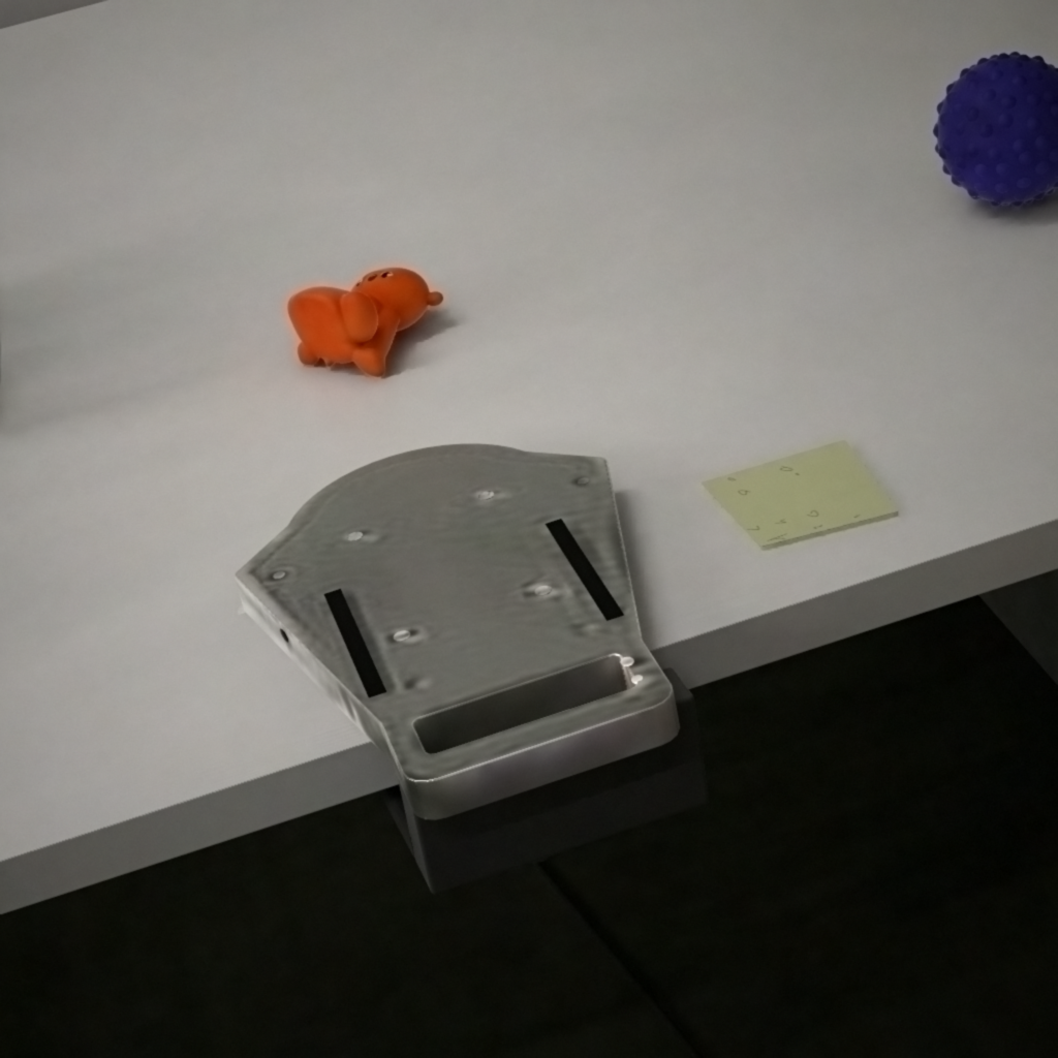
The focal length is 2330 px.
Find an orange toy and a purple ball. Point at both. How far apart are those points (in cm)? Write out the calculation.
Orange toy: pixel (361, 316), depth: about 131.6 cm
Purple ball: pixel (990, 156), depth: about 132.5 cm
Gap in the image plane: about 36.9 cm
Depth gap = 132.5 - 131.6 = 0.9 cm
Straight-line distance = sqrt(gap in the image plane^2 + depth gap^2) = sqrt(36.9^2 + 0.9^2) = 36.9 cm
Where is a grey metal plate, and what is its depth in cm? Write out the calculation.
Position in the image: (428, 628)
Edges: (336, 706), (634, 598)
Apparent size = sqrt((634 - 336)^2 + (706 - 598)^2) = 317 px
Actual size: about 14.2 cm
Distance = focal length * actual size / apparent size = 2330 * 14.2 / 317 = 104.4 cm
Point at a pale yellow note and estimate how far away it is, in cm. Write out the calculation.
Position in the image: (816, 477)
Edges: (732, 516), (871, 475)
Apparent size = sqrt((871 - 732)^2 + (516 - 475)^2) = 145 px
Actual size: about 7.2 cm
Distance = focal length * actual size / apparent size = 2330 * 7.2 / 145 = 115.7 cm
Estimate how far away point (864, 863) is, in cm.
202.6
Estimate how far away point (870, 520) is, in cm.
111.2
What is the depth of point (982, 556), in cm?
108.2
